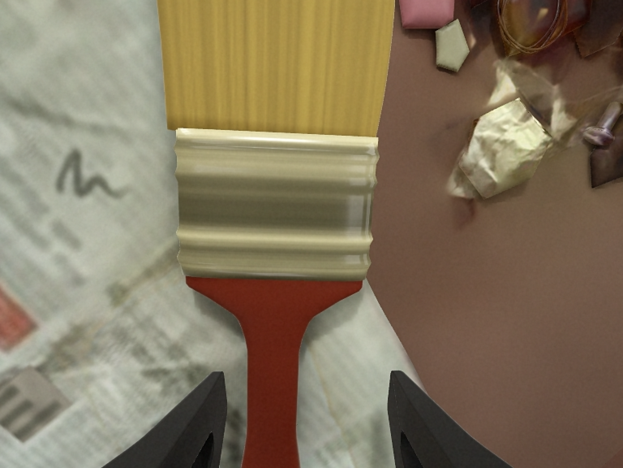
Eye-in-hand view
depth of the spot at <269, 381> 11.5cm
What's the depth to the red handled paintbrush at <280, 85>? 9.5cm
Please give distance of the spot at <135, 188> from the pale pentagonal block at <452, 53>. 85.5cm
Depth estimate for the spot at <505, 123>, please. 78.8cm
